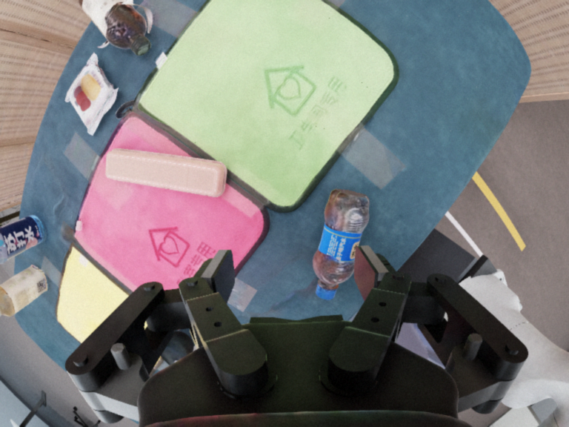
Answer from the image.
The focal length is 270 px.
For this image, determine the depth of the dark brown bottle near 102,12. Answer: ~25.3 centimeters
For this image, determine the depth of the plastic drink bottle near 352,216. Answer: ~32.2 centimeters
For this image, determine the depth of the yellow mat near 86,285. Answer: ~44.0 centimeters
For this image, determine the depth of the pale pink pencil case near 192,173. Answer: ~34.4 centimeters
